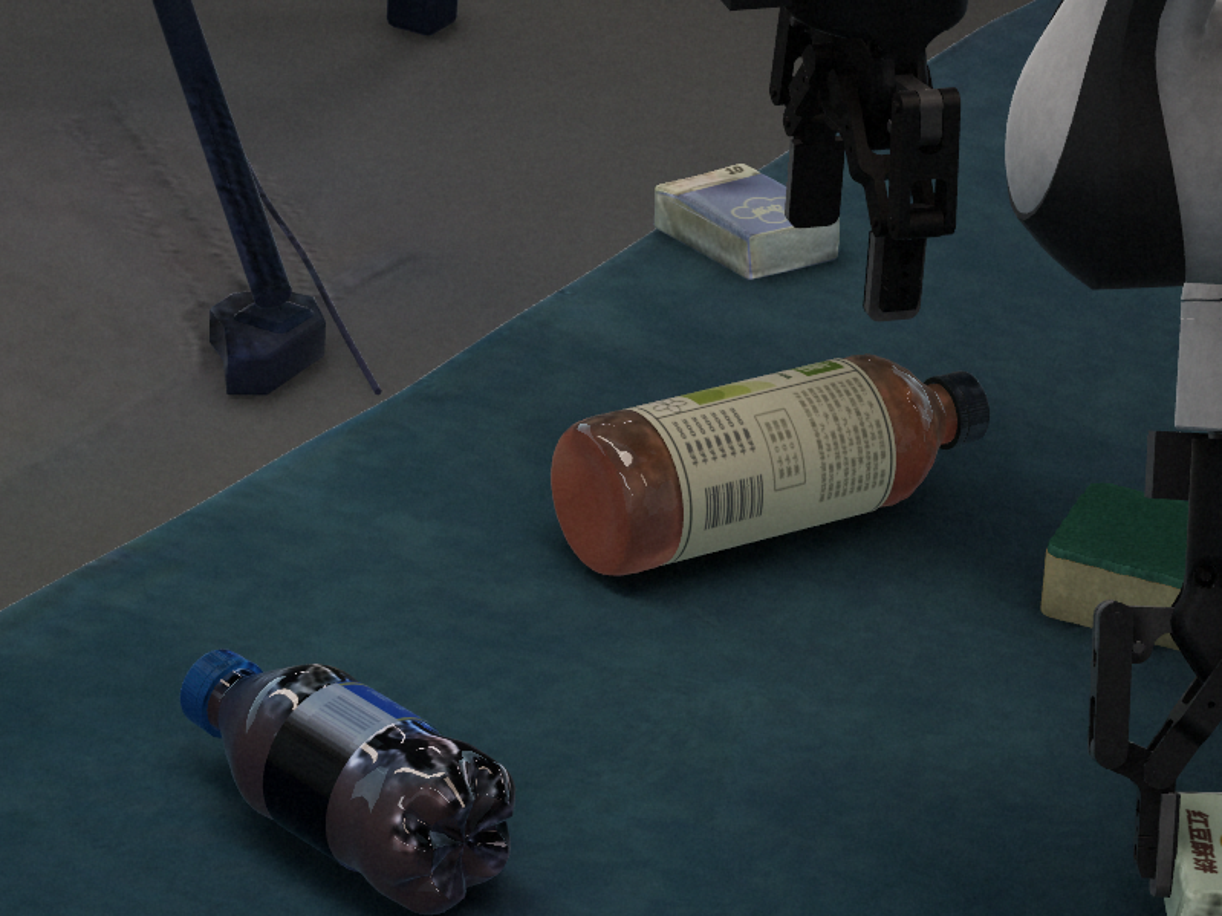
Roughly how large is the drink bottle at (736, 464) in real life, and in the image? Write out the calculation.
Actual span ≈ 17.8 cm
Edges: (555, 508), (955, 413)
Span in the image = √((955 − 555)² + (508 − 413)²) = 411 px
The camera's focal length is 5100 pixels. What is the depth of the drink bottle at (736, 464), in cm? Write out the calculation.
Distance from the camera = focal length × actual span / span in the image = 5100 × 17.8 / 411 = 220.9 cm
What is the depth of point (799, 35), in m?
2.090
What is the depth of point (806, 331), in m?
2.273
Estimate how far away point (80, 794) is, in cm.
189.6
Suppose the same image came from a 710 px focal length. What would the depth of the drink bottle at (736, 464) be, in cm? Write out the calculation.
Distance from the camera = focal length × actual span / span in the image = 710 × 17.8 / 411 = 30.7 cm
